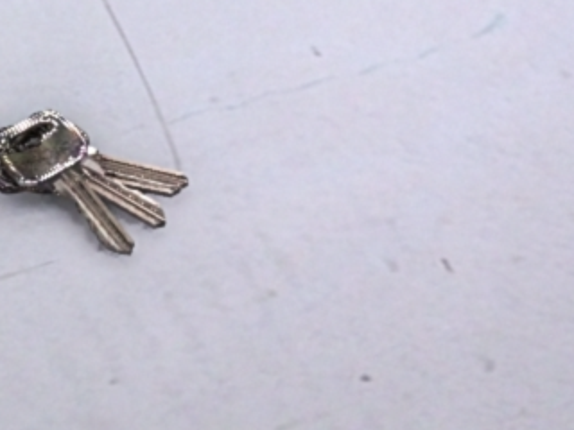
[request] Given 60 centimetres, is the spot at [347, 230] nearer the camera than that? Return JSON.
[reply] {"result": true}
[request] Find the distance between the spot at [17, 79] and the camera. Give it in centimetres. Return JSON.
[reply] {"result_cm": 42.4}
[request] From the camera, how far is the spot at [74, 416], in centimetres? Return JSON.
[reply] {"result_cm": 35.3}
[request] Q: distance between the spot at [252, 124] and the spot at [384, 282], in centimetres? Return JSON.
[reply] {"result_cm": 6.7}
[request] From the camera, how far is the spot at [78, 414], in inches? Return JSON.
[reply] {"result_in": 13.9}
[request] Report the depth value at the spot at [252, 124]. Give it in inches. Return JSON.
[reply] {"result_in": 16.4}
